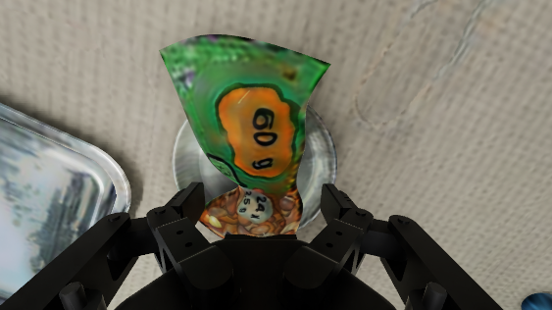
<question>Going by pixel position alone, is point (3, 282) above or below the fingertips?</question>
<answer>Below.</answer>
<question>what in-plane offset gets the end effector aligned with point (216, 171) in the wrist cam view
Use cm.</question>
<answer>Left: 4.6 cm and up: 0.2 cm.</answer>
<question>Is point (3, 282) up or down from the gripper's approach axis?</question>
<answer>Down.</answer>
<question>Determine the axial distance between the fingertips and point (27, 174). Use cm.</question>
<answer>4.2 cm.</answer>
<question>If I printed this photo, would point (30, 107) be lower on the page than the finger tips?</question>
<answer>No.</answer>
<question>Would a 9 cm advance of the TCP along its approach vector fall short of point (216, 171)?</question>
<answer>No.</answer>
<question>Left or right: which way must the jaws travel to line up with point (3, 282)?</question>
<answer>Left.</answer>
